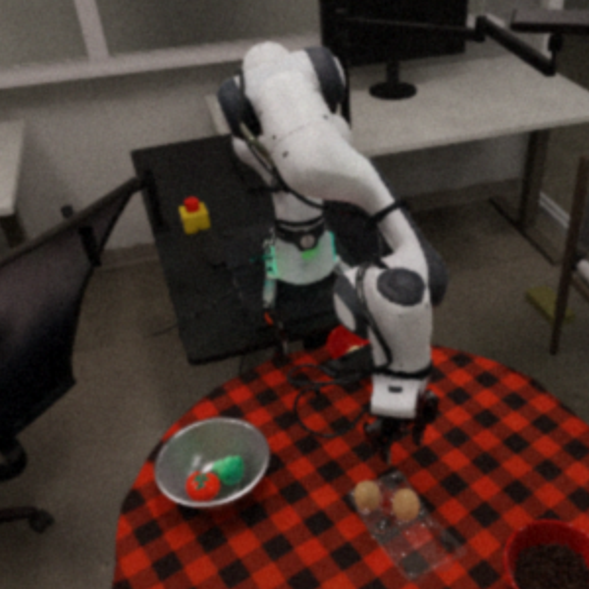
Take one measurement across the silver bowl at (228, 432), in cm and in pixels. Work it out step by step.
Actual size ≈ 19.9 cm
Edge pixels: (155, 464), (268, 464)
Apparent size = 268 - 155 = 113 px
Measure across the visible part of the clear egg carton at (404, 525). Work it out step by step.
Actual size ≈ 10.4 cm
Edge pixels: (379, 546), (425, 508)
Apparent size = √((425 - 379)² + (546 - 508)²) = 60 px
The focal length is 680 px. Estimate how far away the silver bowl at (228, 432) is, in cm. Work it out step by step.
Distance = focal length × actual size / apparent size = 680 × 19.9 / 113 = 119.8 cm
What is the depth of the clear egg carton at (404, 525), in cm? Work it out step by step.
Distance = focal length × actual size / apparent size = 680 × 10.4 / 60 = 117.9 cm
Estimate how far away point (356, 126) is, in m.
2.533
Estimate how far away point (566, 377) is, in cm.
250.9
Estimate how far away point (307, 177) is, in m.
1.004
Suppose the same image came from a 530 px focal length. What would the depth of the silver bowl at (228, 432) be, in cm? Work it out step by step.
Distance = focal length × actual size / apparent size = 530 × 19.9 / 113 = 93.3 cm
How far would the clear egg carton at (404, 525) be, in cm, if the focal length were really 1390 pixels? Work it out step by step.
Distance = focal length × actual size / apparent size = 1390 × 10.4 / 60 = 240.9 cm
